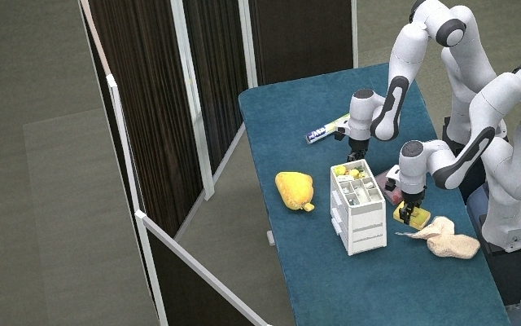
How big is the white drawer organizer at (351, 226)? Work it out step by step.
Actual span ≈ 31.7 cm
Opposite edges: (347, 163), (367, 250)
Span in the image = √((367 - 347)² + (250 - 163)²) = 89 px
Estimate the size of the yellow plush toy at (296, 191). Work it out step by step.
Actual span ≈ 12.6 cm
Opposite edges: (279, 191), (313, 191)
Span in the image = 313 - 279 = 34 px
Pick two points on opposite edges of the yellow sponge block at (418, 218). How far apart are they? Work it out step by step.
Actual span ≈ 7.4 cm
Opposite edges: (415, 228), (423, 209)
Span in the image = √((423 - 415)² + (228 - 209)²) = 21 px
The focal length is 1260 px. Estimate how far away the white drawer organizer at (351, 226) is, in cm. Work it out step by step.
Depth = focal length · actual span / span in the image = 1260 · 31.7 / 89 = 448.8 cm
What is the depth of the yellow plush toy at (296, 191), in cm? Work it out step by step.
Depth = focal length · actual span / span in the image = 1260 · 12.6 / 34 = 466.9 cm
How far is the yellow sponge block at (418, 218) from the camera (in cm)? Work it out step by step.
Depth = focal length · actual span / span in the image = 1260 · 7.4 / 21 = 444.0 cm
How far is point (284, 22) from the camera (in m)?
5.683
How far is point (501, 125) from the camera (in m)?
4.742
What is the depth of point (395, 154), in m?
4.757
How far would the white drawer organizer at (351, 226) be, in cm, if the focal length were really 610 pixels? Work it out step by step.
Depth = focal length · actual span / span in the image = 610 · 31.7 / 89 = 217.3 cm
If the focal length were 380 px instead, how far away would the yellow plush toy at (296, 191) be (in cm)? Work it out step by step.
Depth = focal length · actual span / span in the image = 380 · 12.6 / 34 = 140.8 cm
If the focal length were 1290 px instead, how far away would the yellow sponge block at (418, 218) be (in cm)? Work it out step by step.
Depth = focal length · actual span / span in the image = 1290 · 7.4 / 21 = 454.6 cm
